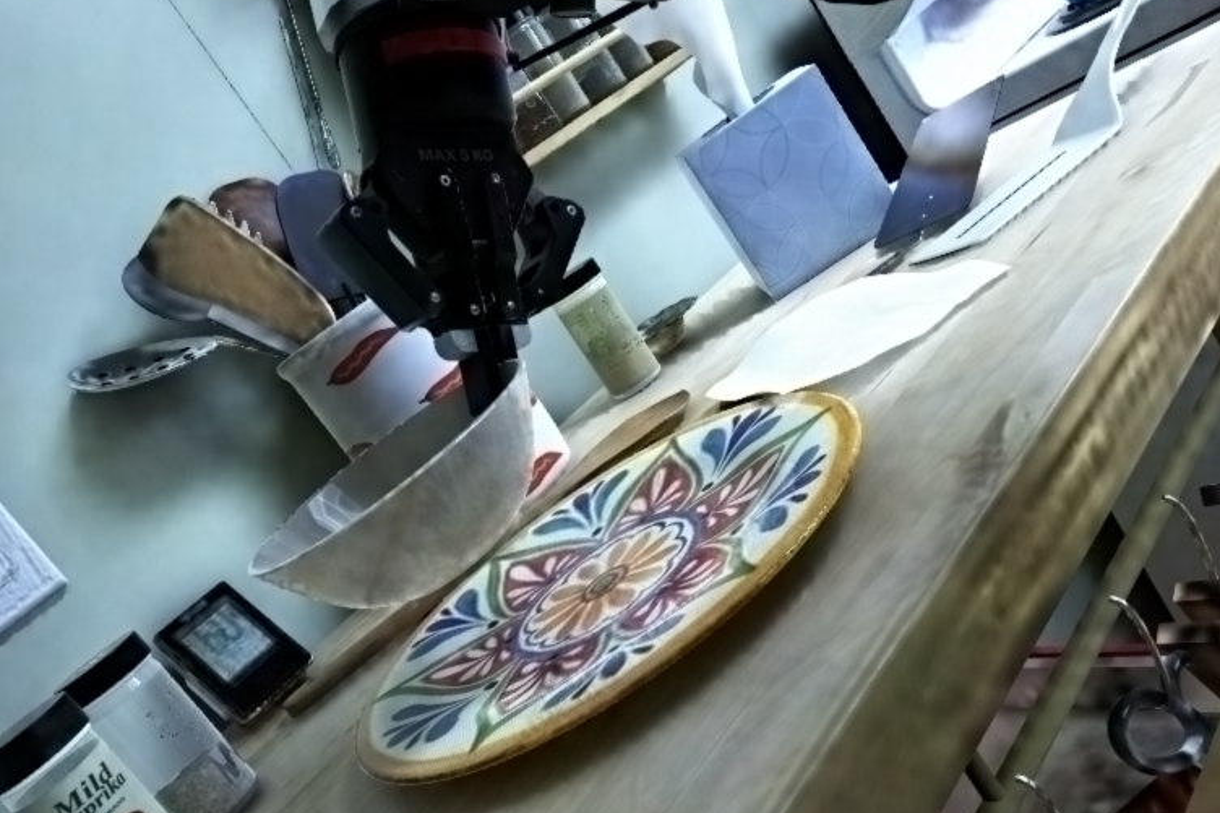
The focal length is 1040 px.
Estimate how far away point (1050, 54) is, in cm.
97.4
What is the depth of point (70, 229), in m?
0.720
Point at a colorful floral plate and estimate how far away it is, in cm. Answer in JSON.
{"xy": [696, 533], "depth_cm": 45.9}
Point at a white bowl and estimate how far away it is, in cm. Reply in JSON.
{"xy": [429, 516], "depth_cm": 37.9}
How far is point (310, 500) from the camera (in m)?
0.487
